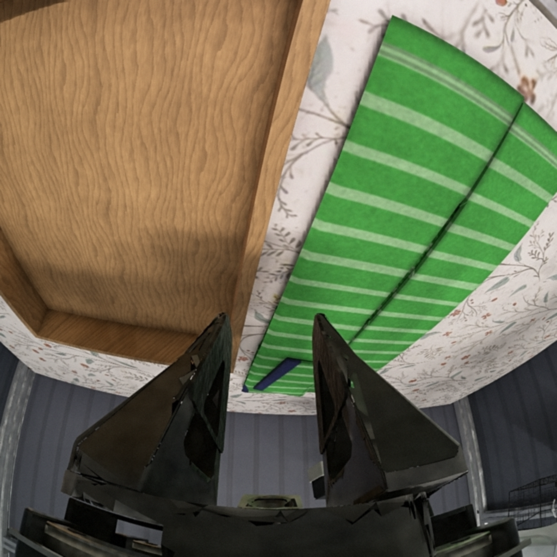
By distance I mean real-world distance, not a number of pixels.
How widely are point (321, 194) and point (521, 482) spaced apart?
83.0 centimetres

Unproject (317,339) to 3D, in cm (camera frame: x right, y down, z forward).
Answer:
(1.4, 2.2, 10.0)

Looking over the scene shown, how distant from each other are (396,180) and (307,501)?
0.644 m

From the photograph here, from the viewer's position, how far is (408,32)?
7.8 cm

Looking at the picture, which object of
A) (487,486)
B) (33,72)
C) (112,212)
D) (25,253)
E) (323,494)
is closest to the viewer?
(33,72)

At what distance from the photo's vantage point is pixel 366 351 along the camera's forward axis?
0.303 m

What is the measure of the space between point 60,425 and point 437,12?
831 millimetres

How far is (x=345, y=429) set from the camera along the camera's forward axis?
3.51 inches

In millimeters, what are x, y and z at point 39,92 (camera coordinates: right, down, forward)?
(-125, -98, 88)

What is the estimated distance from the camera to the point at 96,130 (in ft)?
0.372

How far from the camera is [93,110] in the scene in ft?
0.342

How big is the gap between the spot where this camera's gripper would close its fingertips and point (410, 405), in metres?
0.068

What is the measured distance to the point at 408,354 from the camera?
0.341 m

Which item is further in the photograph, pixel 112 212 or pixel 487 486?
pixel 487 486

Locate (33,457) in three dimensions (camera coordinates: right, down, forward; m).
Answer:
(-0.562, 0.409, 0.384)

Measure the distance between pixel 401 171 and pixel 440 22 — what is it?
0.084m

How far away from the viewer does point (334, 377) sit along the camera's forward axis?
74mm

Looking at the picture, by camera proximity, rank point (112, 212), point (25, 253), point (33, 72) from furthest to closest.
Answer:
1. point (25, 253)
2. point (112, 212)
3. point (33, 72)

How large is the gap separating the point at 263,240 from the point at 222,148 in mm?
51

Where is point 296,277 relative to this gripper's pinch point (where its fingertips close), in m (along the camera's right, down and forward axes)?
(0.016, -0.019, 0.088)

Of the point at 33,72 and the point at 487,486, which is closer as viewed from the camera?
the point at 33,72

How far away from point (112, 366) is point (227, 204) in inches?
14.31

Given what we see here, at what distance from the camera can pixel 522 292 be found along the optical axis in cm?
24.1

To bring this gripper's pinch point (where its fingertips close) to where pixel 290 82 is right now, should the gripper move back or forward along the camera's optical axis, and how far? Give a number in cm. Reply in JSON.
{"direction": "back", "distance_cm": 3.7}

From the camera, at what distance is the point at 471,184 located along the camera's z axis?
13.4 centimetres

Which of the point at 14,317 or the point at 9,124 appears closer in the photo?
the point at 9,124

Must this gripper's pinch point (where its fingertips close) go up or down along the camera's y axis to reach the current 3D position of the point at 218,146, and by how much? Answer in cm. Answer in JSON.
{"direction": "up", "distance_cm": 8.4}
